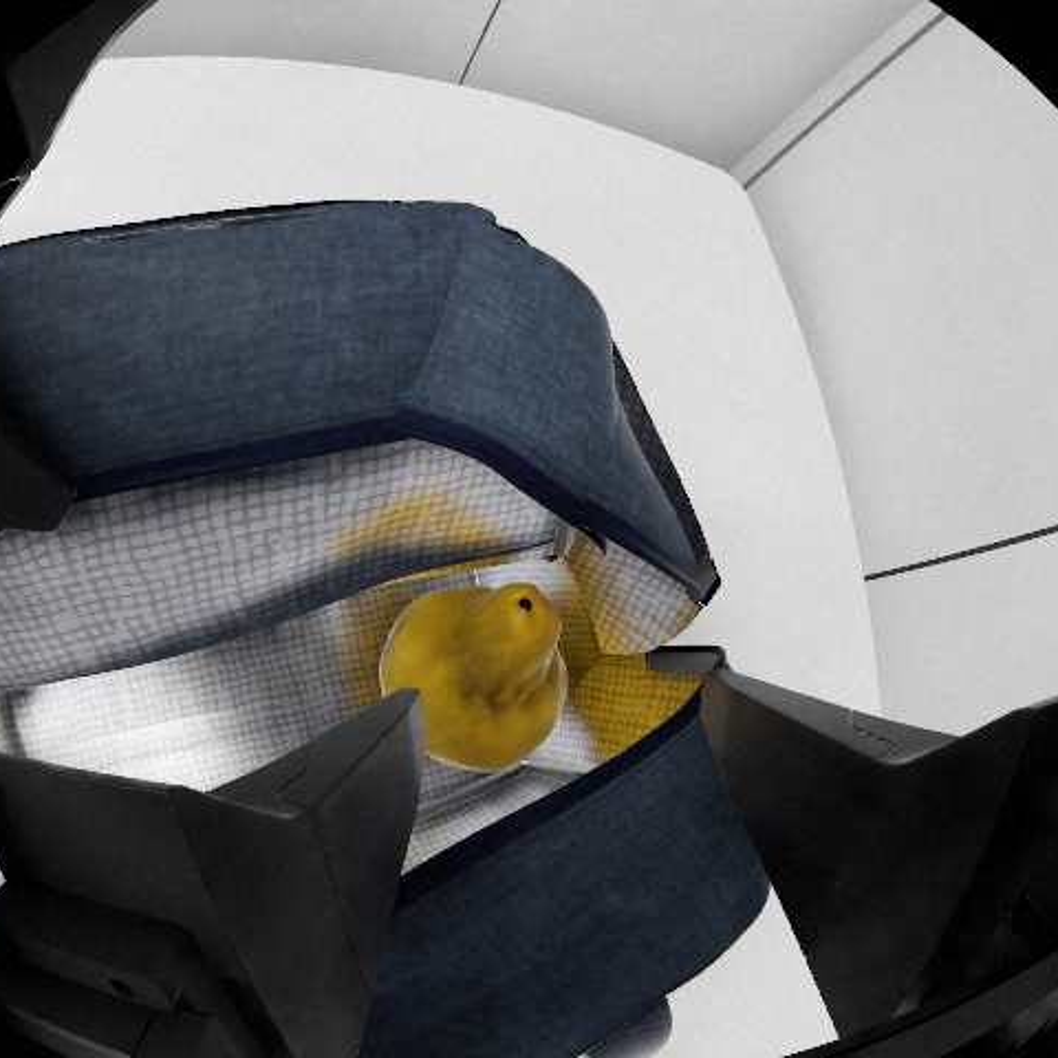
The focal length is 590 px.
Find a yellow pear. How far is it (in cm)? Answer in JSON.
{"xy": [505, 677], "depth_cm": 18.0}
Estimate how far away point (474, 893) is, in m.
0.104
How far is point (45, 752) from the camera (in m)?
0.175
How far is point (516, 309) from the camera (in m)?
0.118
